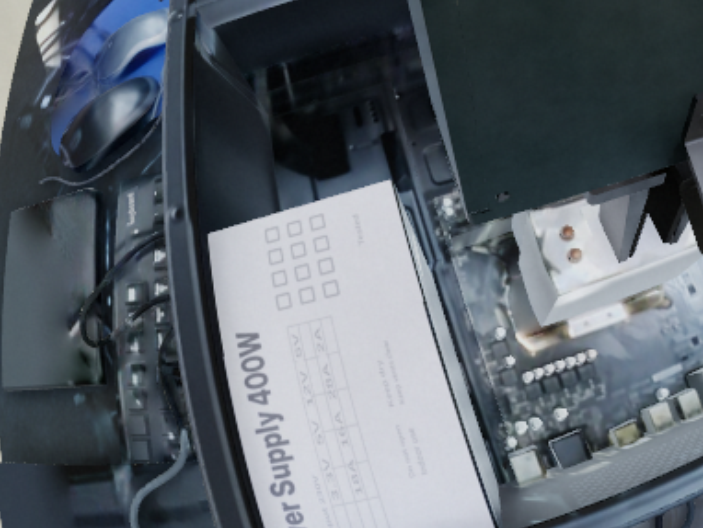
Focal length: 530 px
How far from the white power supply at pixel x=343, y=269 is the point at x=368, y=264? Use a full sentence.
The estimated distance from the white power supply at pixel x=343, y=269 to the point at x=368, y=264 is 10 mm.
Quick one: depth of the white power supply at pixel x=343, y=269? Use a full sentence.
The range from the camera to the white power supply at pixel x=343, y=269 is 197 mm.
Along the viewing direction, how far away is the dark grey keyboard at pixel x=140, y=435? Use a full sentence.
The picture puts the dark grey keyboard at pixel x=140, y=435 at a depth of 383 mm.
Is the point at x=529, y=131 less than 64 mm out from the lens? Write 1 for yes and 0 for no.
0
